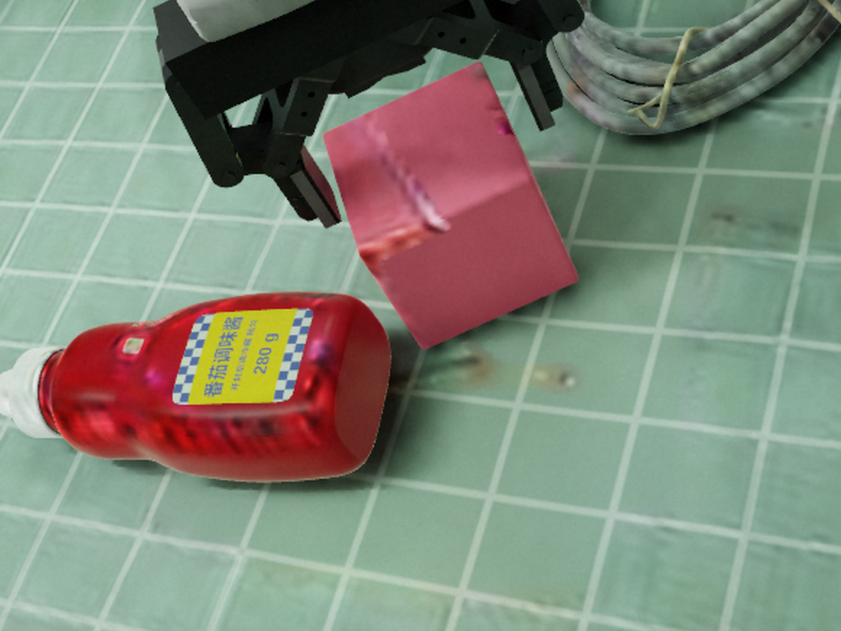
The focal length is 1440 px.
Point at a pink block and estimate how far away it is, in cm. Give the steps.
Pixel: (483, 251)
Opposite edges: (395, 100), (493, 319)
Apparent size = sqrt((493 - 395)**2 + (319 - 100)**2) = 240 px
True size ~ 9.7 cm
Depth = focal length * true size / apparent size = 1440 * 9.7 / 240 = 58.2 cm
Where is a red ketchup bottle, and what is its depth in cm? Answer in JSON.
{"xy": [261, 377], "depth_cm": 55.1}
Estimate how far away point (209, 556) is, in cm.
57.4
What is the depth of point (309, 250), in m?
0.647
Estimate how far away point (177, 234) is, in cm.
68.3
